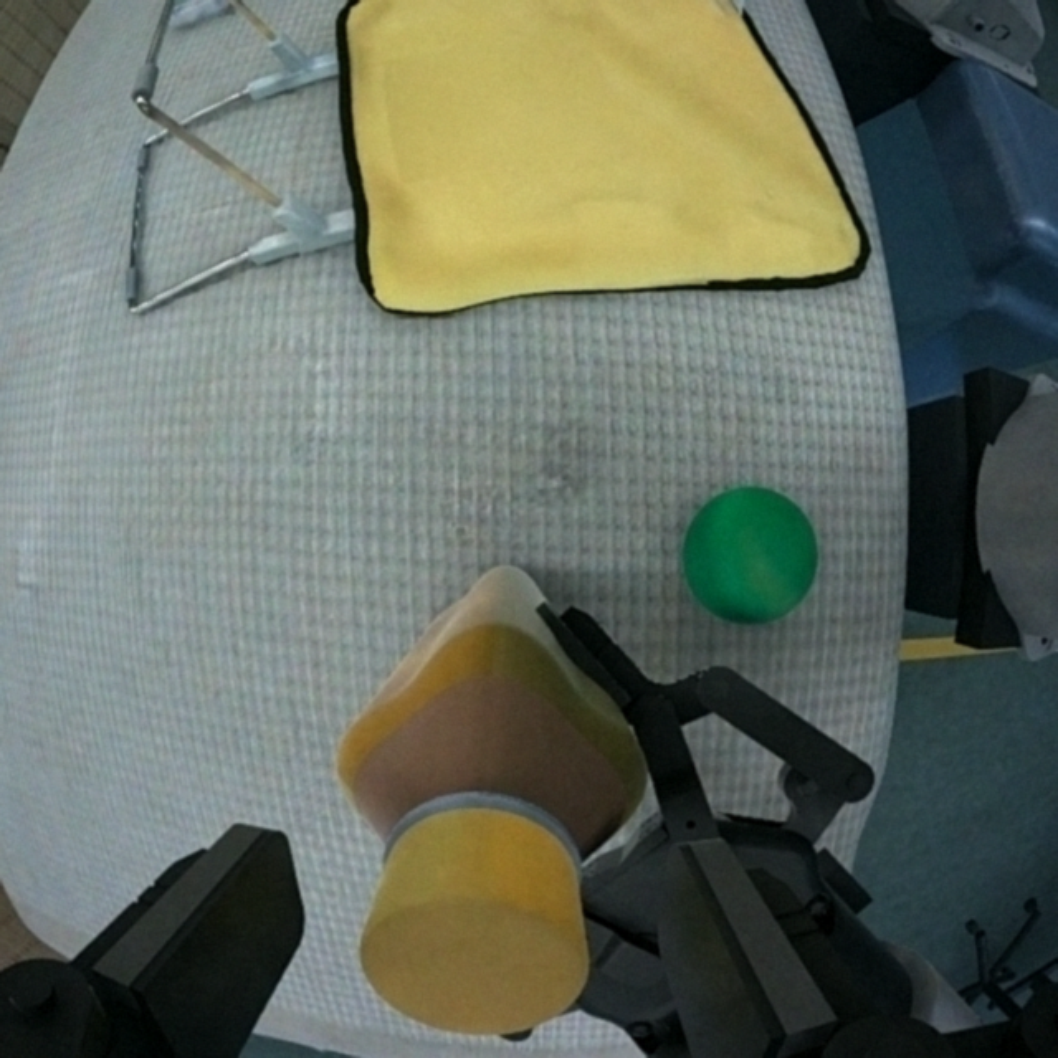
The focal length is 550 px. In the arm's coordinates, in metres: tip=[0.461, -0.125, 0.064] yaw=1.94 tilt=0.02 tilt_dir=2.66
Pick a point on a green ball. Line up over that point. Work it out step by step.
Green ball: pixel (746, 562)
Going straight down, the gripper lands at: (479, 860)
Error right in the image ≈ 0.095 m
Error up in the image ≈ 0.037 m
Image right, in the arm's axes = (cos(yaw), sin(yaw)) = (cos(1.94), sin(1.94)) = (-0.361, 0.933)
Image up, in the arm's axes = (-sin(yaw), cos(yaw)) = (-0.933, -0.361)
Move = error right · image right + error up · image up = 0.095 · (-0.361, 0.933) + 0.037 · (-0.933, -0.361) = (-0.069, 0.075) m
Target = tip + move = (0.461, -0.125) + (-0.069, 0.075) = (0.392, -0.050) m
Length of the move = √((-0.069)² + 0.075²) = 0.102 m
Lined up already (within 0.02 m)? 0.102 ≥ 0.02, so no
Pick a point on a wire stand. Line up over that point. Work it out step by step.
Wire stand: pixel (316, 227)
Going straight down, the gripper lands at: (479, 860)
Error right in the image ≈ -0.098 m
Error up in the image ≈ 0.204 m
Image right, in the arm's axes = (cos(yaw), sin(yaw)) = (cos(1.94), sin(1.94)) = (-0.361, 0.933)
Image up, in the arm's axes = (-sin(yaw), cos(yaw)) = (-0.933, -0.361)
Move = error right · image right + error up · image up = -0.098 · (-0.361, 0.933) + 0.204 · (-0.933, -0.361) = (-0.155, -0.165) m
Target = tip + move = (0.461, -0.125) + (-0.155, -0.165) = (0.306, -0.290) m
Length of the move = √((-0.155)² + (-0.165)²) = 0.226 m
Lined up already (within 0.02 m)? 0.226 ≥ 0.02, so no
